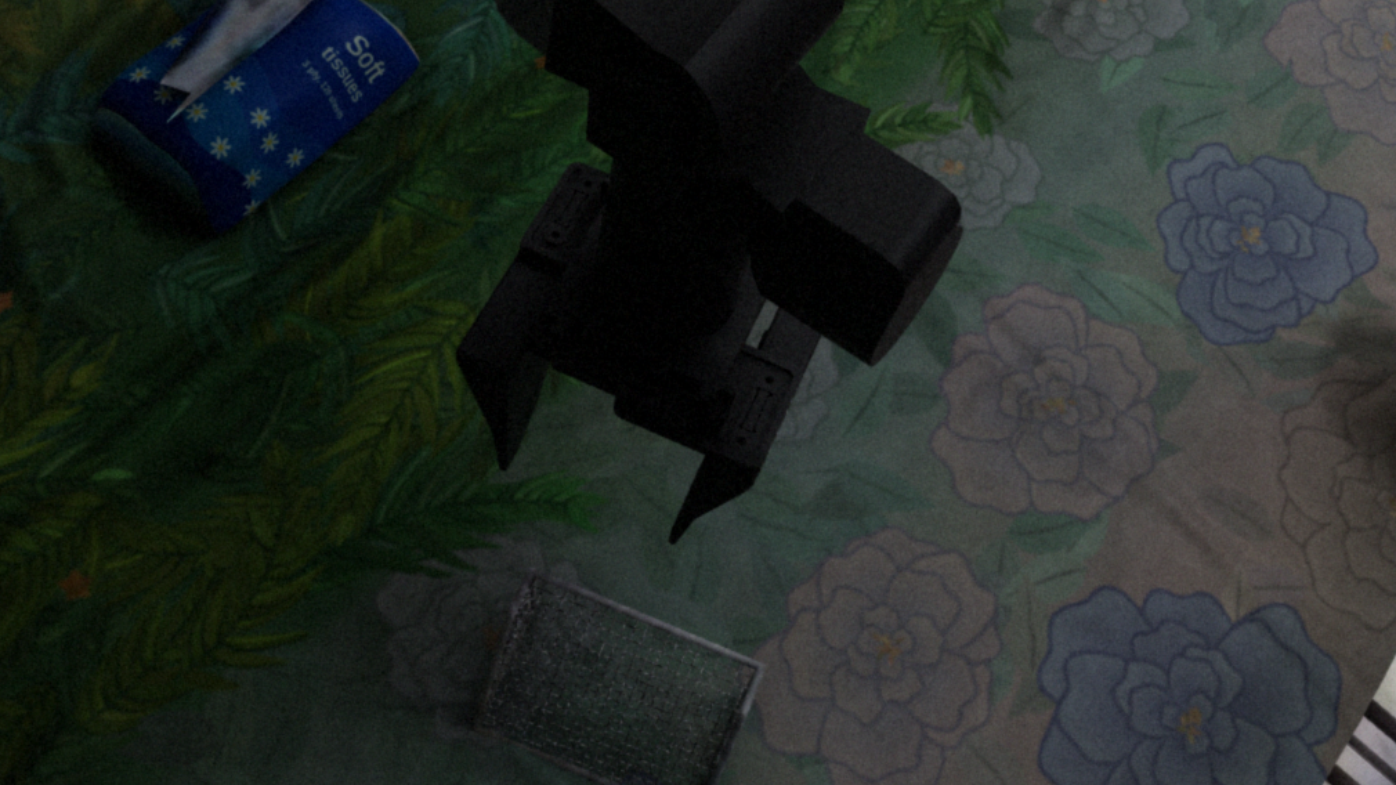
Taking depth into account, the white goal located at (524,614) and the blue tissue pack located at (231,61) are 31.3 cm apart.
